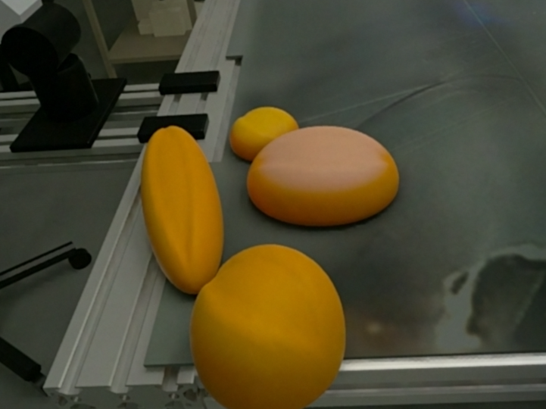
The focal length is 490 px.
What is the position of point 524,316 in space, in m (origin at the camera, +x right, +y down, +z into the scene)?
(0.150, 0.066, 0.287)

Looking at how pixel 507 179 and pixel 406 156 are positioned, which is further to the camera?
pixel 406 156

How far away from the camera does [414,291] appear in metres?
0.308

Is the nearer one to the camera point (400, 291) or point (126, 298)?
point (400, 291)

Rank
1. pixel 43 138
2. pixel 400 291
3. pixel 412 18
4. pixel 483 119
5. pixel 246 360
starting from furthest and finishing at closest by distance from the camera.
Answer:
pixel 412 18 → pixel 43 138 → pixel 483 119 → pixel 400 291 → pixel 246 360

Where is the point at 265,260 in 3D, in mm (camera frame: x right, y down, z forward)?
(-4, 29, 255)

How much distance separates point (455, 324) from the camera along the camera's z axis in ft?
0.945

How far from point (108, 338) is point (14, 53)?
0.289 metres

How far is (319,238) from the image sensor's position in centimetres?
35.0

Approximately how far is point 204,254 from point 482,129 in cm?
27.5

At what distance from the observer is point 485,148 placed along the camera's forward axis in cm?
40.6

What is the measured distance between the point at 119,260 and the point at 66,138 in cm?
16.9

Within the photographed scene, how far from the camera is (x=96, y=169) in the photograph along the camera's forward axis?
1.628ft

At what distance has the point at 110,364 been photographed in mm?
302

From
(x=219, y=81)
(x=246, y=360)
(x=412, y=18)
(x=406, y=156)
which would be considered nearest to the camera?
(x=246, y=360)

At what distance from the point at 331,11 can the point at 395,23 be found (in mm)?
97

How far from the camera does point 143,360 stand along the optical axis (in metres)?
0.301

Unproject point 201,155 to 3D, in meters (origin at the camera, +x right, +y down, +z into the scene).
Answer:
(-0.056, -0.039, 0.388)

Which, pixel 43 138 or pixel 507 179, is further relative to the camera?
pixel 43 138

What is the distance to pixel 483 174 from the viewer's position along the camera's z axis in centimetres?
38.2

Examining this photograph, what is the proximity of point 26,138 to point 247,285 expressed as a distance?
0.348 metres

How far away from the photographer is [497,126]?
427 mm

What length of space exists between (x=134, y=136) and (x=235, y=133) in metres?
0.129
